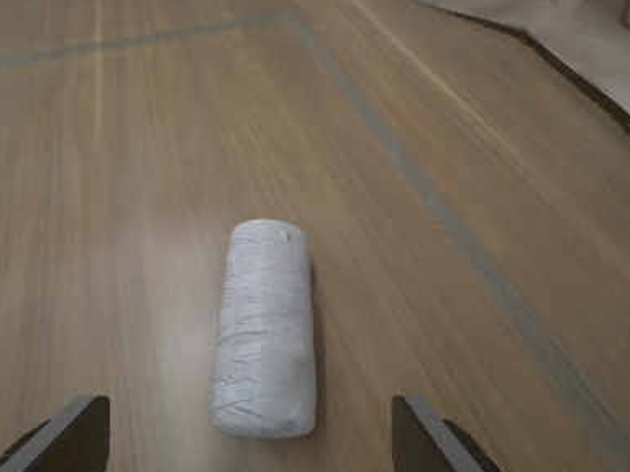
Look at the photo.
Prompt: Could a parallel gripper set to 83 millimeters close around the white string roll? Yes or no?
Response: Yes

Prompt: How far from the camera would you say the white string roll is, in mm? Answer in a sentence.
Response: The white string roll lies at roughly 146 millimeters from the camera.

